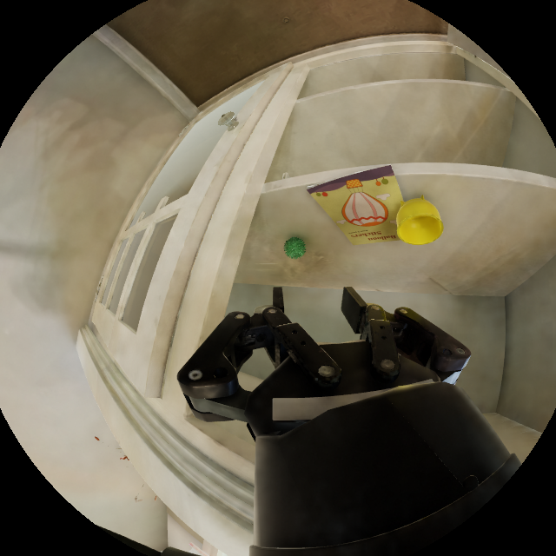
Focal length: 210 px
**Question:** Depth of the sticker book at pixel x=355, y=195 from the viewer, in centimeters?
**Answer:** 22.1

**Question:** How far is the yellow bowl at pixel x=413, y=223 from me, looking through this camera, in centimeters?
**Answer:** 22.2

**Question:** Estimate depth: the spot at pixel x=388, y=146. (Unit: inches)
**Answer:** 15.3

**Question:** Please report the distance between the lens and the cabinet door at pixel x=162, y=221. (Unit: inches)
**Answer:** 12.6

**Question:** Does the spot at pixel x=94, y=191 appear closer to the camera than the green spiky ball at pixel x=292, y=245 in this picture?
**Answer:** no

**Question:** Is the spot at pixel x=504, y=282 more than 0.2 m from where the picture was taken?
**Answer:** yes

